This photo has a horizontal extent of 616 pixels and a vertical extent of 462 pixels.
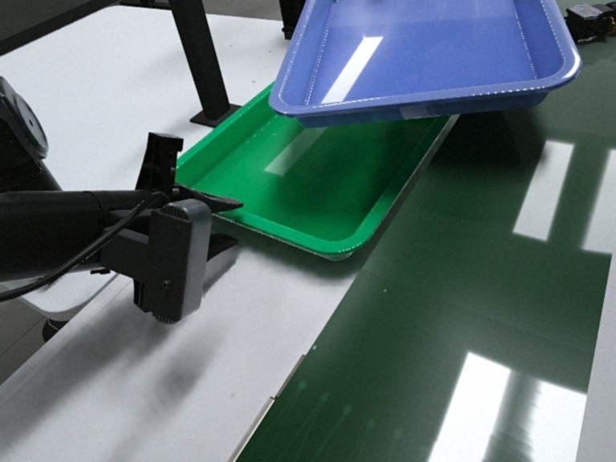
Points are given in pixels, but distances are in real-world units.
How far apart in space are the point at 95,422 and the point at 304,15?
1.478 ft

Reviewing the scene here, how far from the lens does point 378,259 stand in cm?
30.7

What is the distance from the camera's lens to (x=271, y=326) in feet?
1.181

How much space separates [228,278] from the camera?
15.85 inches

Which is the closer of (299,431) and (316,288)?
(299,431)

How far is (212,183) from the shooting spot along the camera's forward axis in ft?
1.647

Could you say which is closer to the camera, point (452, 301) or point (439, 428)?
point (439, 428)

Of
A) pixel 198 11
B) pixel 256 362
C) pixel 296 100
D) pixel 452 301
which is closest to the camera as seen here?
pixel 452 301

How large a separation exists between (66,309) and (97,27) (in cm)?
81.9

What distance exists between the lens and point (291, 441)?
0.227m

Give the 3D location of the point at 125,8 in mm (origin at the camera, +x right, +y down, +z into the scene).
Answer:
(-443, -540, 1057)

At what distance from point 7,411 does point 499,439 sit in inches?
13.68

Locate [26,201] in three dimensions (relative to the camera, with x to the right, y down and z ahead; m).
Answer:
(-0.172, -0.018, 0.266)

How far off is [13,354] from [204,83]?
115.8 centimetres

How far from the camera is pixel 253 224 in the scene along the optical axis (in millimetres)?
400

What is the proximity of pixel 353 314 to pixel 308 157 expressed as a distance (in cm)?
27.8

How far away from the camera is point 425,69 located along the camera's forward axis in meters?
0.420

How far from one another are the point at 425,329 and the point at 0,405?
327mm

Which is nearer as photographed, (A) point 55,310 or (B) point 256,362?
(B) point 256,362

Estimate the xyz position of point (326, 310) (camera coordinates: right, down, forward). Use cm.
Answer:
(1.5, 6.7, 36.5)

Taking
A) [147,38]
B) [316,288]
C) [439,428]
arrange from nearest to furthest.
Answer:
[439,428]
[316,288]
[147,38]

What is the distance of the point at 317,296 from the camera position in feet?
1.235

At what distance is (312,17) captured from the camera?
0.501 m
